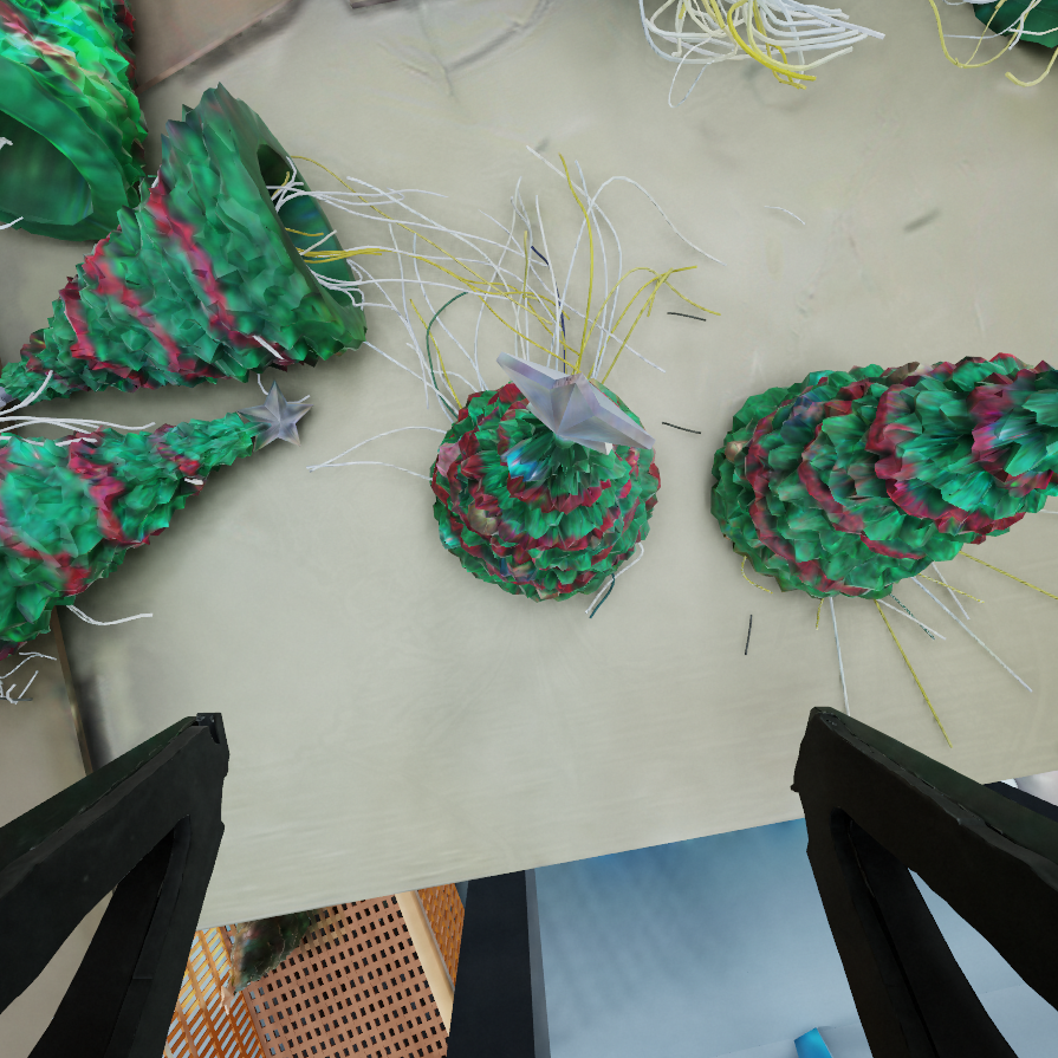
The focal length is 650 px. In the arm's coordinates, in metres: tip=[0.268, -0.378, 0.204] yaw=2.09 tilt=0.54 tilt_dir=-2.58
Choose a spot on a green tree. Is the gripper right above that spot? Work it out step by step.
Green tree: at (524, 485)
Where the gripper would land: (509, 621)
Error right in the picture ≈ 0.005 m
Error up in the picture ≈ 0.049 m
Picture right, in the arm's axes = (cos(yaw), sin(yaw)) = (cos(2.09), sin(2.09)) = (-0.496, 0.868)
Picture up, in the arm's axes = (-sin(yaw), cos(yaw)) = (-0.868, -0.496)
Move = error right × picture right + error up × picture up = 0.005 × (-0.496, 0.868) + 0.049 × (-0.868, -0.496) = (-0.045, -0.020) m
New position = tip + move = (0.268, -0.378) + (-0.045, -0.020) = (0.223, -0.398) m
Length of the move = √((-0.045)² + (-0.020)²) = 0.049 m
Lined up (within 0.02 m)? 0.049 ≥ 0.02, so no
